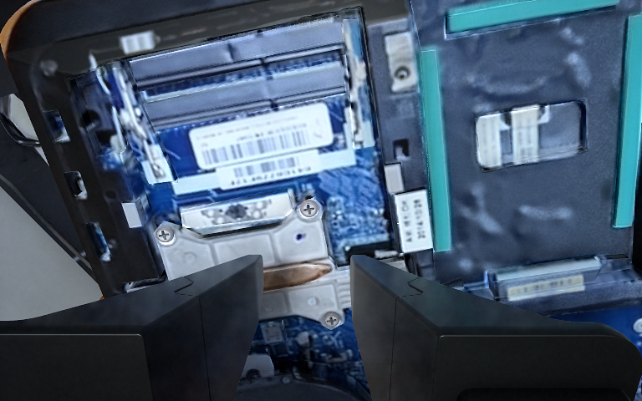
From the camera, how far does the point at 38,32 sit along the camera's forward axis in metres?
0.153

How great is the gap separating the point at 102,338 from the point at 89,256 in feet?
0.409

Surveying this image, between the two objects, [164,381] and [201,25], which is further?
[201,25]

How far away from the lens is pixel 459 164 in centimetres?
16.9

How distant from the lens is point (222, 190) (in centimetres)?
17.3

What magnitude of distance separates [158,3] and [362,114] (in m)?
0.072

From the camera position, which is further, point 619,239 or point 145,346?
point 619,239

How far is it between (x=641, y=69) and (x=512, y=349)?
0.132m

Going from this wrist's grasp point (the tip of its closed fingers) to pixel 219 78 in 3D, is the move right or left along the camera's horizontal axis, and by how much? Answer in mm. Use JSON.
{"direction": "left", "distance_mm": 29}

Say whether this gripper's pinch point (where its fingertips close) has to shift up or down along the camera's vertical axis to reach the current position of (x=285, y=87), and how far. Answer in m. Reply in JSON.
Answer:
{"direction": "up", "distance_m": 0.056}

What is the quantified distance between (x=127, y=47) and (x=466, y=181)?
0.391 feet

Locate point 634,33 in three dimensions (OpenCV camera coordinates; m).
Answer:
(0.097, -0.052, 0.151)

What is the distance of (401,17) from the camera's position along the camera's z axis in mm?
143

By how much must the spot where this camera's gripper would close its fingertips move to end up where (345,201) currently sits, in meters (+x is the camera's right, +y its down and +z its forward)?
(0.013, -0.019, 0.033)

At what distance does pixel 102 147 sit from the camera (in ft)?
0.538

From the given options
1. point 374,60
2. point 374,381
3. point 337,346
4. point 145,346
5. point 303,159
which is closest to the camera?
point 145,346

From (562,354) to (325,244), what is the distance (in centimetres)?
11.0

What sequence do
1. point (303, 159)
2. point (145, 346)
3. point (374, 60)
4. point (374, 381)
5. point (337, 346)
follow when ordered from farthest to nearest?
point (337, 346) > point (303, 159) > point (374, 60) > point (374, 381) > point (145, 346)

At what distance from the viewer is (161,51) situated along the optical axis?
0.149 meters

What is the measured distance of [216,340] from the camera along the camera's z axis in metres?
0.097

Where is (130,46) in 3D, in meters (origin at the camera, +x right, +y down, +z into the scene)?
(-0.058, -0.047, 0.149)

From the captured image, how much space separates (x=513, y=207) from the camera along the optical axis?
17.5 cm

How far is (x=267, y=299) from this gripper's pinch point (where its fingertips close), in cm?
4.6

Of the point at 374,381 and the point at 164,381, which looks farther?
the point at 374,381

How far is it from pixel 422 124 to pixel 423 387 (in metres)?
0.097

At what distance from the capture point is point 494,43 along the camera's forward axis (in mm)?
154

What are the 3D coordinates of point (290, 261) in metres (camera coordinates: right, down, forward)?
(-0.011, 0.022, 0.175)
